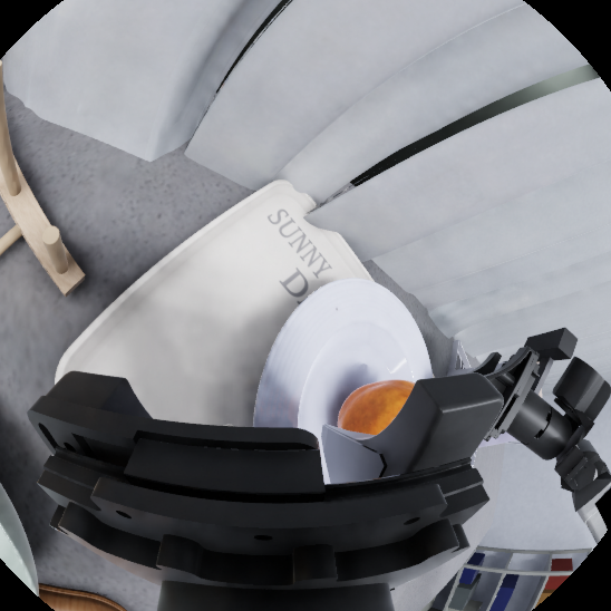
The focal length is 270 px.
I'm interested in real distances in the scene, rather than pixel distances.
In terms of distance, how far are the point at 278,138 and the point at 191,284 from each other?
11.9 centimetres

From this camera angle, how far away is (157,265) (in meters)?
0.137

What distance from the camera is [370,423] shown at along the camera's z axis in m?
0.162

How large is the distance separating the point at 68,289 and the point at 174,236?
0.271ft

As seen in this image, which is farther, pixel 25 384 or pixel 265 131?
pixel 265 131

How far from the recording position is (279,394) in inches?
5.63

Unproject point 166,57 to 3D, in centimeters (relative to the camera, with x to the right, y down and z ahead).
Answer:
(-8.4, -15.6, 9.6)

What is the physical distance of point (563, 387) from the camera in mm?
189

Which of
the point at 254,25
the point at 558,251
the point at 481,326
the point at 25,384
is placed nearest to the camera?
the point at 25,384

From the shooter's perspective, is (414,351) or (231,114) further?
(414,351)

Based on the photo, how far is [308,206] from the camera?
0.244 meters

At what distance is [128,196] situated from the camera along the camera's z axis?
0.480 feet

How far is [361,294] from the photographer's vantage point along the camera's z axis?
21.1cm

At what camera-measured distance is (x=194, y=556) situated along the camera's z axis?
23 millimetres

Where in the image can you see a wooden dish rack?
(29, 215)

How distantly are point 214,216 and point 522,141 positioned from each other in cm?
23.5

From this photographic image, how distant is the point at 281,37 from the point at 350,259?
0.208 m

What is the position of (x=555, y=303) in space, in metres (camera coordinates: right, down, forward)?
(0.439, -0.005, 0.318)
